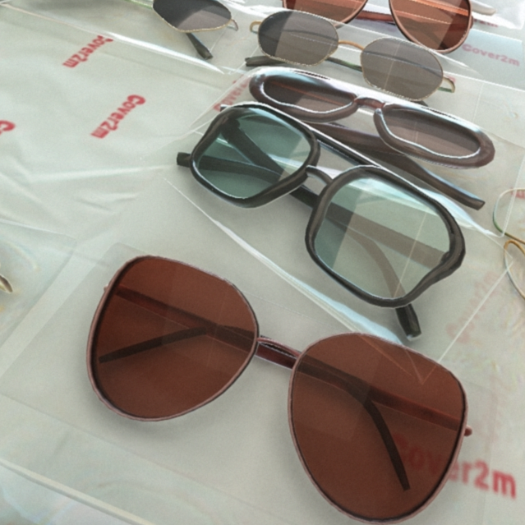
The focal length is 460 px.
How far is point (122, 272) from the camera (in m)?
0.17
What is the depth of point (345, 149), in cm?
21.1
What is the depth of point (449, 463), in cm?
15.1
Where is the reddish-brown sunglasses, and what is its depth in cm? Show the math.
Pixel: (393, 418)
Edge pixels: (97, 307), (454, 466)
Span in the image = sqrt((454 - 97)^2 + (466 - 307)^2) = 391 px
Real span: about 13.6 cm
Distance = focal length * real span / span in the image = 460 * 13.6 / 391 = 16.0 cm
